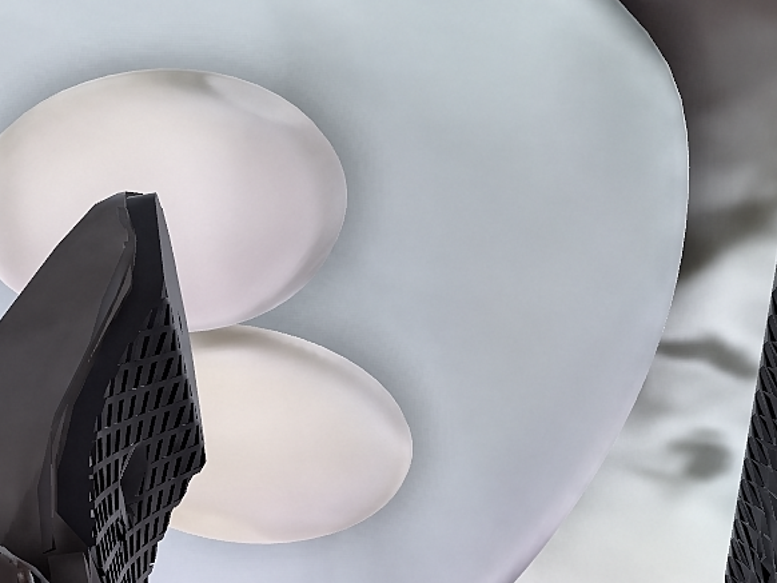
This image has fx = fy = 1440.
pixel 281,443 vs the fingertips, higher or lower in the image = lower
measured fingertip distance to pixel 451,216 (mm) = 45
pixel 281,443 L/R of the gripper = left
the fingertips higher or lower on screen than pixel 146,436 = higher
